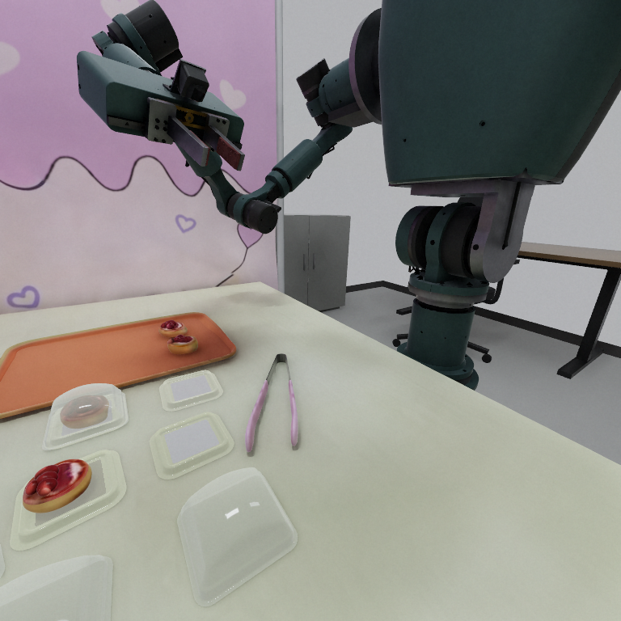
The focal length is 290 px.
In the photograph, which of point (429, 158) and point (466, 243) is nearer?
point (429, 158)

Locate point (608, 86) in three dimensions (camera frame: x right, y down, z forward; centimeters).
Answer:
(31.2, -23.5, 30.5)

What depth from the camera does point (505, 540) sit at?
0.21 metres

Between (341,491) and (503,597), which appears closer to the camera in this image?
(503,597)

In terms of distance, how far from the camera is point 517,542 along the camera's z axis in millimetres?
211

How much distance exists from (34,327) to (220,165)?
469 millimetres

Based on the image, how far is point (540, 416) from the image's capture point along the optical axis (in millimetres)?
1456

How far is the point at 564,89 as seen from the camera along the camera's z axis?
0.29 meters

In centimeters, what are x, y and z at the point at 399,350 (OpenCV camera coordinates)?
(17.4, 7.8, 56.5)

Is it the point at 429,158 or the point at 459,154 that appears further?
the point at 429,158

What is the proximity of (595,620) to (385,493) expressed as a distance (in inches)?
5.18

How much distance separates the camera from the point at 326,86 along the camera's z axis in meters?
0.60

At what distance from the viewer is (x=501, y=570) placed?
7.66 inches

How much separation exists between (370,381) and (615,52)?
0.43 m

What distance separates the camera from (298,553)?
20.1cm

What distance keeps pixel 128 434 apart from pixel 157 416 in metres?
0.03

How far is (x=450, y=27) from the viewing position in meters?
0.35

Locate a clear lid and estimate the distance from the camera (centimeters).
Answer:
(244, 503), 20.0 centimeters
